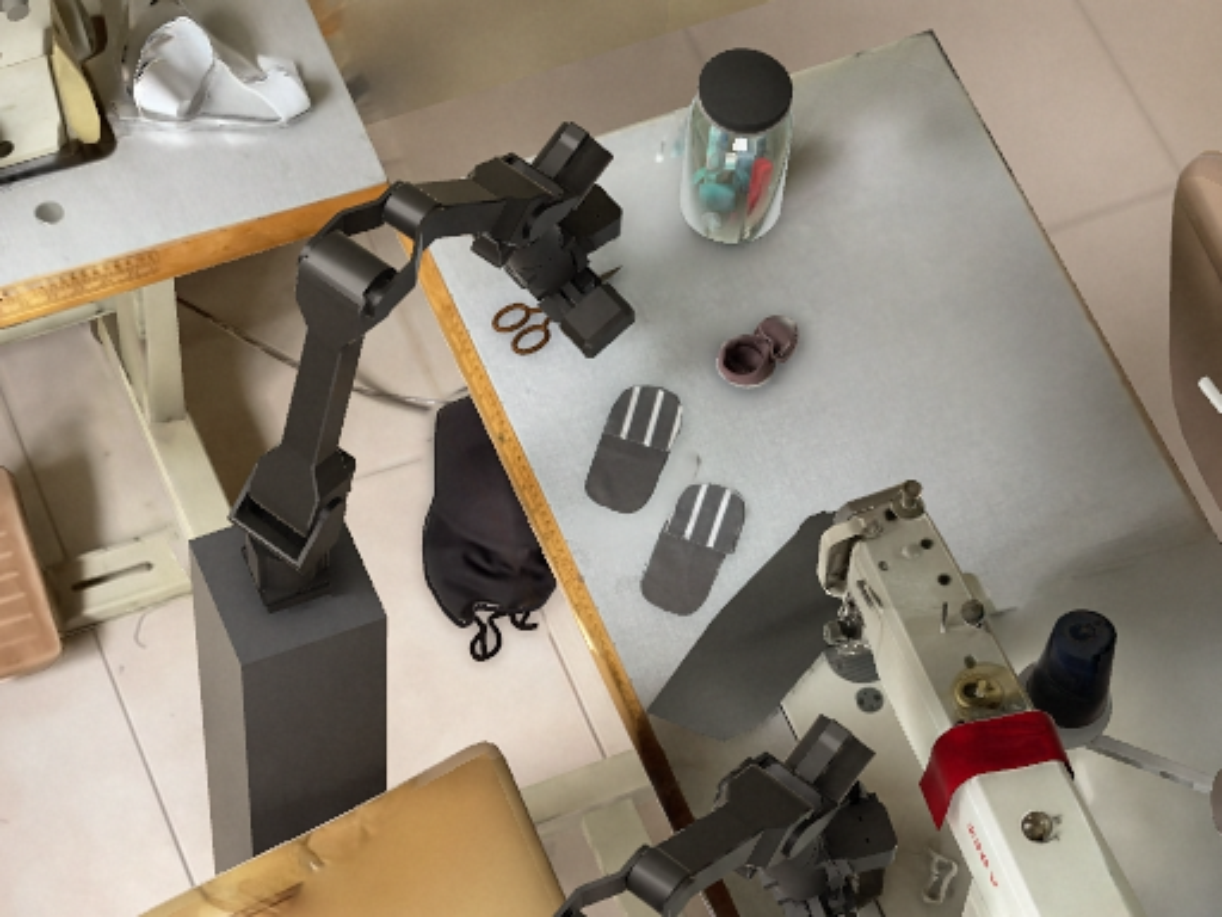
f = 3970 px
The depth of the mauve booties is 12.3 feet.
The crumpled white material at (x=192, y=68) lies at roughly 12.6 feet from the camera.
